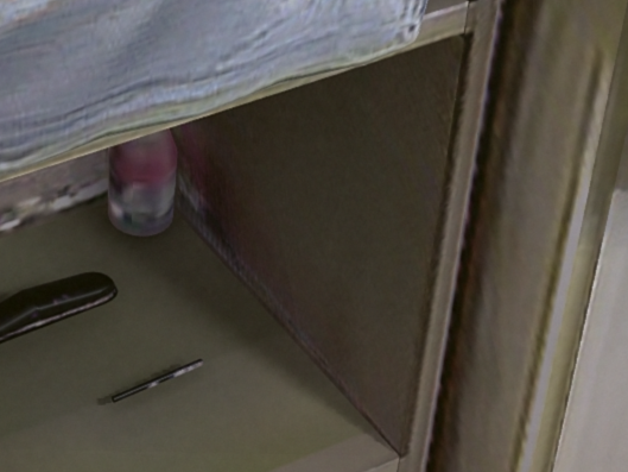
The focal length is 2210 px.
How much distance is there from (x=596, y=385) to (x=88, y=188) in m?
0.37

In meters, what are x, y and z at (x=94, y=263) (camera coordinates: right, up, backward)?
(-0.130, -0.016, -1.311)

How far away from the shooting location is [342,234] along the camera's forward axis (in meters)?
1.18

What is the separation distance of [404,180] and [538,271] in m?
0.08

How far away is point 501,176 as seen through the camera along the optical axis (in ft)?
3.56

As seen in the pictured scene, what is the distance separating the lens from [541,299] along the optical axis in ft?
3.57

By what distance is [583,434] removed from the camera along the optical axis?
3.774 feet

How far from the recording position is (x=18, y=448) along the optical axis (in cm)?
119.2

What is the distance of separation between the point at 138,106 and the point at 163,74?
0.02m

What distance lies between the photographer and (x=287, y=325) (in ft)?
4.18

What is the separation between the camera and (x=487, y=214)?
1.11 metres

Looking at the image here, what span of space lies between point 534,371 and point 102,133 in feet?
1.01

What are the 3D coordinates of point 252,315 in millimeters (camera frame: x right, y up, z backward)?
(-36, -46, -1287)

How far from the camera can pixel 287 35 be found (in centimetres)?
92.6

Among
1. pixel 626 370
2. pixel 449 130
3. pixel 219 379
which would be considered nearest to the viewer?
pixel 449 130

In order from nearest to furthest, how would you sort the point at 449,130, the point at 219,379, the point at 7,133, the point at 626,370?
the point at 7,133 → the point at 449,130 → the point at 626,370 → the point at 219,379

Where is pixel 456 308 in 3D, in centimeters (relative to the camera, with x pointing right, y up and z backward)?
(7.5, -3.8, -116.4)

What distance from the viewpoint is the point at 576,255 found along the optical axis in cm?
105.1

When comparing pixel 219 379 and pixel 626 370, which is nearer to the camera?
pixel 626 370

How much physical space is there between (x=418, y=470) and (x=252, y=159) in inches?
7.74

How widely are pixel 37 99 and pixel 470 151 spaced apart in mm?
276

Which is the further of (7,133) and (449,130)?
(449,130)
